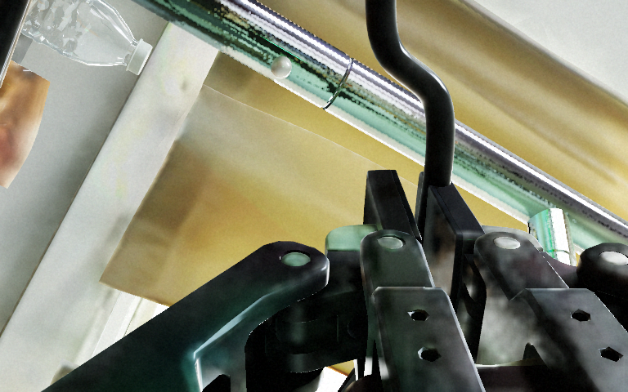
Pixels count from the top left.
Operator: how far apart the black coat hanger at [382, 43] and the spot at [134, 282]
I need it in centimetres. A rough figure will do.
Robot: 105 cm
Operator: What depth does the camera see the black coat hanger at [382, 43] at (centimetres)? A rough figure will do.
Robot: 14 cm
Operator: Which of the spot at [134, 282] and the spot at [234, 98] is at the front, depth-wise?
Robot: The spot at [134, 282]
Operator: Which lies at the greater depth: the spot at [566, 86] or the spot at [492, 162]?
Robot: The spot at [566, 86]
Operator: From where this photo was taken, how far away is the spot at [86, 199] (centimetres)? A rough figure will do.
Robot: 123 cm
Operator: which one closer to camera, the spot at [239, 42] or the spot at [182, 145]?
Robot: The spot at [239, 42]
Operator: What is the direct line distance between the spot at [234, 98] and the spot at [86, 199] (centimetres)? A rough figure will do.
Robot: 35 cm
Operator: Please give distance of the spot at [182, 145] from the spot at [492, 162]. I need it in centimetres. A rough figure will do.
Robot: 90 cm
